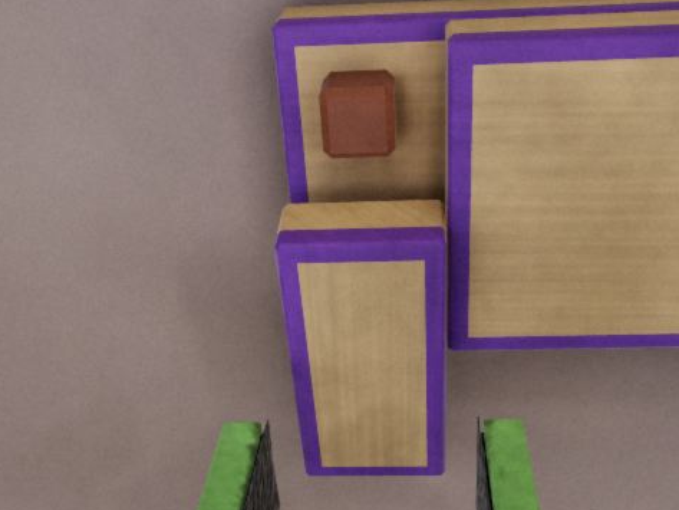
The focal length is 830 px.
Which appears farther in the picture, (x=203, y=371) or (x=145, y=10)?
(x=203, y=371)

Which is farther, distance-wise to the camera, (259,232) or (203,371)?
(203,371)

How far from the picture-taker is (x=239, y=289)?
203 millimetres

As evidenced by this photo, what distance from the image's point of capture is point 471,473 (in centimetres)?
22.7

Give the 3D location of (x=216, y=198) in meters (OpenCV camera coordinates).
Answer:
(-0.028, -0.013, 0.191)

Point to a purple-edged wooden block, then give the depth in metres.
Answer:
[392, 336], 0.161 metres

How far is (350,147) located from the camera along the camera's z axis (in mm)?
153

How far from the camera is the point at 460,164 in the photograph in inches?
5.84

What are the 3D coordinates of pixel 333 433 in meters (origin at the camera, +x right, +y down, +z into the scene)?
(-0.001, 0.038, 0.177)

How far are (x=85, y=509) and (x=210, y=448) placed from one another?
47 millimetres

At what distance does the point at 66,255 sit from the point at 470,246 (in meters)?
0.101

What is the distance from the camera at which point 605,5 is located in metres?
0.154

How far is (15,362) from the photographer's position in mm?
218

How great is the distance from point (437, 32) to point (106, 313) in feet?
0.359

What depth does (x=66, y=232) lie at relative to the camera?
0.198 metres

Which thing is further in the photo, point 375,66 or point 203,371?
point 203,371

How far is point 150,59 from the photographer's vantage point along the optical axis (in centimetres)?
17.6

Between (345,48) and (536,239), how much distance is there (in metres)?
0.050
